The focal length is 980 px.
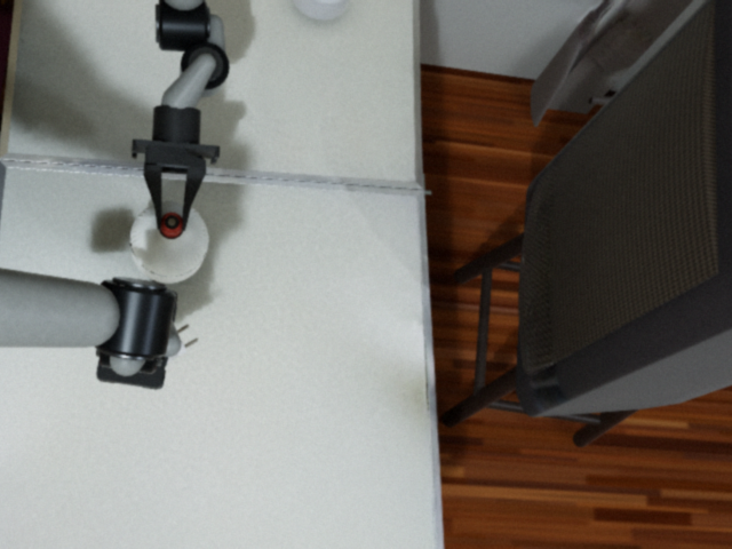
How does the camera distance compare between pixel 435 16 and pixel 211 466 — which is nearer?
pixel 211 466

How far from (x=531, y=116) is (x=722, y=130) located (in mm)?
1243

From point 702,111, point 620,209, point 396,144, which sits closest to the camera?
point 702,111

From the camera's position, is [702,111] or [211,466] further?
[211,466]

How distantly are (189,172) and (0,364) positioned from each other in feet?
1.192

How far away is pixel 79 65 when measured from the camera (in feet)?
4.575

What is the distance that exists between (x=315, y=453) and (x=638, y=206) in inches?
21.09

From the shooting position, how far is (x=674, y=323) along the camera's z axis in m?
1.185

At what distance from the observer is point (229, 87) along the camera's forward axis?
143.5cm

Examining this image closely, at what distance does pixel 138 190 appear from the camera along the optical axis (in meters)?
1.363

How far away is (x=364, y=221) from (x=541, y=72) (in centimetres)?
111.1

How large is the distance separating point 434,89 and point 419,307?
3.446 feet

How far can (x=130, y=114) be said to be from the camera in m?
1.392

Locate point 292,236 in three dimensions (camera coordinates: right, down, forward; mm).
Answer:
(-105, -55, 1389)

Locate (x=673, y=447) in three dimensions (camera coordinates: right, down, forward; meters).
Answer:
(0.683, 0.386, 2.175)

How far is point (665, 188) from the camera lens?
1214 millimetres

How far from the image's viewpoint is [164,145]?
1145 mm

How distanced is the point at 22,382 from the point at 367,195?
544 millimetres

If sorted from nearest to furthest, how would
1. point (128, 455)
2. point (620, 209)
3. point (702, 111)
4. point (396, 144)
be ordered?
point (702, 111), point (128, 455), point (620, 209), point (396, 144)

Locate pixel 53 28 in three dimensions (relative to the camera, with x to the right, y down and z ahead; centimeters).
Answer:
(-45.0, -35.4, 140.1)

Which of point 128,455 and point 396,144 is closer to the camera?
point 128,455

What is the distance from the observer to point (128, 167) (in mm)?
1369

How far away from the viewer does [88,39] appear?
1.408 metres
